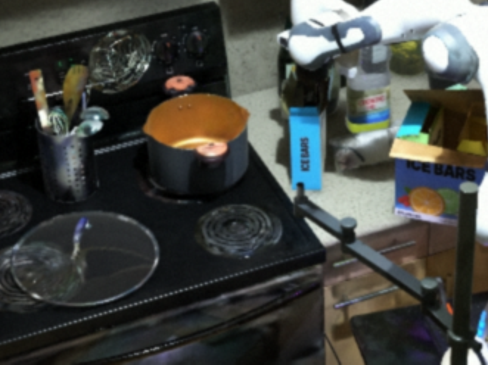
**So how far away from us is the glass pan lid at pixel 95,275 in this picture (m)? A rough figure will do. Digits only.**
2.8

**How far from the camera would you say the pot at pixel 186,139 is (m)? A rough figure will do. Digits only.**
3.2

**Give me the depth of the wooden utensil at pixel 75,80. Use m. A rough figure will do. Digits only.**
3.0

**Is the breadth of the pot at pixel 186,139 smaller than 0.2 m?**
No

